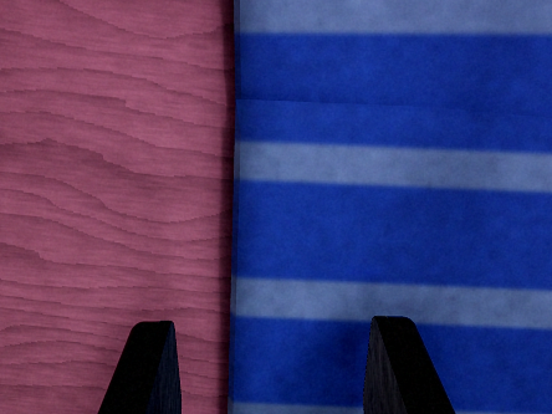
Prompt: What's the depth of the spot at <492, 131> in this frame? Report lengths in cm. Digits only.
Response: 8.6

Prompt: What's the range from the camera to the spot at <165, 30>? Report lengths in cm. Digits only.
Response: 9.0

Prompt: What's the camera's distance to the spot at <184, 323>? Report lengths in cm. Digits only.
Response: 10.2

Prompt: The spot at <129, 112> — depth? Report lengths in cm. Digits only.
Response: 9.3

Prompt: If I'm looking through this camera, how far away is the spot at <465, 384>? Report lengths in cm. Digits only.
Response: 9.6

